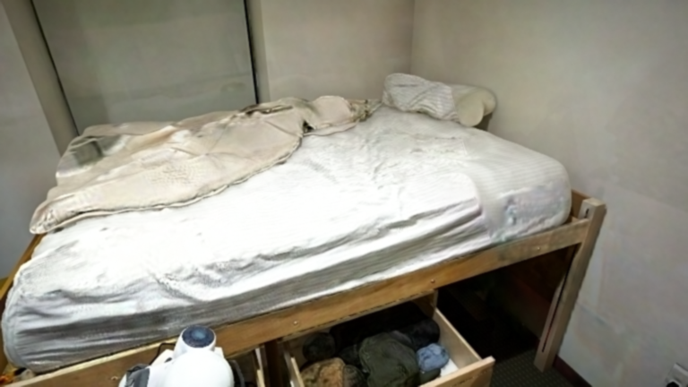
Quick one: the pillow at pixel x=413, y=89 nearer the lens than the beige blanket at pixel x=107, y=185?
No
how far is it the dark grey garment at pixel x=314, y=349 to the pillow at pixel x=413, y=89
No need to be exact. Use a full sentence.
distance from the dark grey garment at pixel x=314, y=349 to the pillow at pixel x=413, y=89 is roughly 1.6 m
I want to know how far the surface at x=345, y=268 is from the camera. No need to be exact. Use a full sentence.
The z-distance from the camera to the surface at x=345, y=268 is 1.2 m.
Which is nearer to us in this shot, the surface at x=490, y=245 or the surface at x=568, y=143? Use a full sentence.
Depth-wise, of the surface at x=490, y=245 and the surface at x=568, y=143, the nearer is the surface at x=490, y=245.
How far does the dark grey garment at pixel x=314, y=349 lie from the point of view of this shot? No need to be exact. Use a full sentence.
In this image, the depth of the dark grey garment at pixel x=314, y=349 is roughly 1.4 m.
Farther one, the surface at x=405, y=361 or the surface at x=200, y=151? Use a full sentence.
When the surface at x=405, y=361 and the surface at x=200, y=151 are compared by camera distance, the farther is the surface at x=200, y=151.
